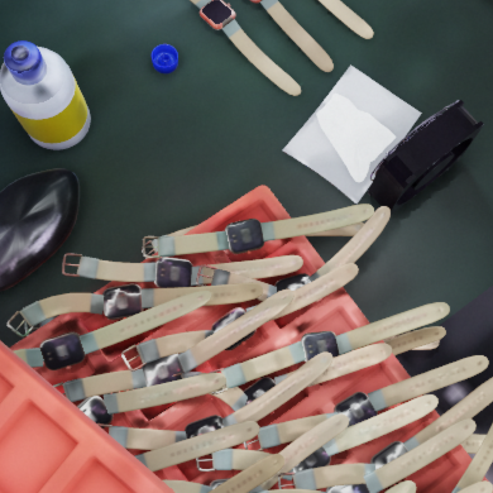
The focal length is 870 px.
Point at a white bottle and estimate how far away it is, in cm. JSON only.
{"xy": [43, 119], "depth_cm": 96.1}
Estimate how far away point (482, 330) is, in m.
1.027
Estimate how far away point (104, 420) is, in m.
0.888
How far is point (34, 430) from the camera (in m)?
0.736
